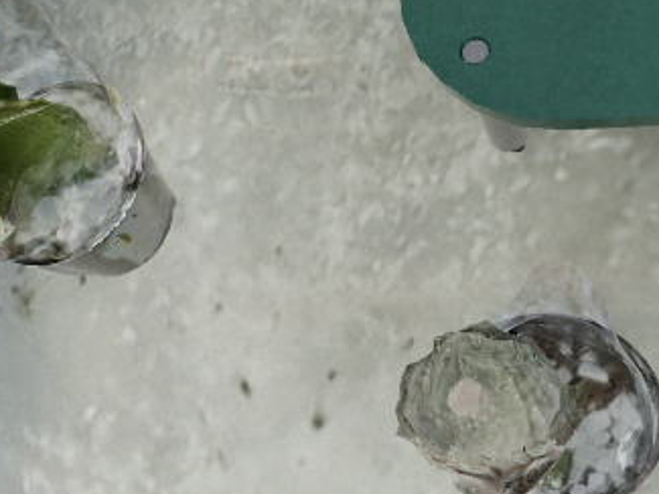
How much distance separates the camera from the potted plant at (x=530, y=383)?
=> 58.1 centimeters
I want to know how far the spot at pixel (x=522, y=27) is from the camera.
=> 56.1 centimeters
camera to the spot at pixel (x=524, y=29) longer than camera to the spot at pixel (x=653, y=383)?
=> no
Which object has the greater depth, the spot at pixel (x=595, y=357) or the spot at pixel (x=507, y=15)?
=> the spot at pixel (x=595, y=357)
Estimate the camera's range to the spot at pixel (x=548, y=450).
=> 58.1 centimeters
